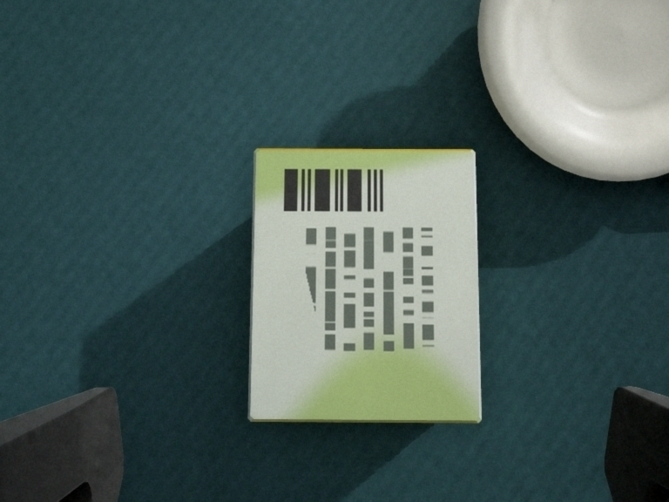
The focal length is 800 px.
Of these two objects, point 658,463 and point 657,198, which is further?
point 657,198

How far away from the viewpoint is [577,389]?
19.0cm

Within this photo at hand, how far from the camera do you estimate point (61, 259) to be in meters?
0.195

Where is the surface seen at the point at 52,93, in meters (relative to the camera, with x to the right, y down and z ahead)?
(-0.071, -0.039, 0.200)

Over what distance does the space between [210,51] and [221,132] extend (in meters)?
0.021

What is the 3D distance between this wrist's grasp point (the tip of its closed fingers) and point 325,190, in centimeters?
5.3

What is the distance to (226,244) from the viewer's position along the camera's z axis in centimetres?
19.6

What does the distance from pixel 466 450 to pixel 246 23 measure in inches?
4.69

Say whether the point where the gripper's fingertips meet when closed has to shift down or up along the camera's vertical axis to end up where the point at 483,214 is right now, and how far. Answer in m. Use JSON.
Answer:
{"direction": "up", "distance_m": 0.034}

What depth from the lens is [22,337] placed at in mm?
192

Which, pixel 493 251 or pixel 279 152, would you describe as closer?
pixel 279 152

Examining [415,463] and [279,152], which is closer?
[279,152]

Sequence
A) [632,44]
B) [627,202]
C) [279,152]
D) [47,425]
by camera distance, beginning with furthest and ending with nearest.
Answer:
[627,202] → [632,44] → [279,152] → [47,425]

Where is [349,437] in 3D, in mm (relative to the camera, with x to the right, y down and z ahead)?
(4, 44, 189)

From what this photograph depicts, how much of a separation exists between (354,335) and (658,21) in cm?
9.9

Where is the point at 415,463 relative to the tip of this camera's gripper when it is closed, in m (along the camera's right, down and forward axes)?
(0.015, 0.025, 0.072)

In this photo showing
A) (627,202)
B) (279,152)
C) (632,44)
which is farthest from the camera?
(627,202)

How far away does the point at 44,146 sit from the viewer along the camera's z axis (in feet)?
0.650

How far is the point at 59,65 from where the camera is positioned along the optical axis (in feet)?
0.658

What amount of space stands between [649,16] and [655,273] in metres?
0.061

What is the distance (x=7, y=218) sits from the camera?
0.195 metres

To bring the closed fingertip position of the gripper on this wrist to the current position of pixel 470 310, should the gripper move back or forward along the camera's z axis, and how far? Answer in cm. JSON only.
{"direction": "forward", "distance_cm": 3.3}

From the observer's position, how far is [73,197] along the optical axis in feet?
0.645

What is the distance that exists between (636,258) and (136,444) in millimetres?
129

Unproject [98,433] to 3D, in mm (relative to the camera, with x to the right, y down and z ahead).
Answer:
(-31, 24, 105)

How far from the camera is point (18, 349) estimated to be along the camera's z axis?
19.1 cm

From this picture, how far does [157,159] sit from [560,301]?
0.346 feet
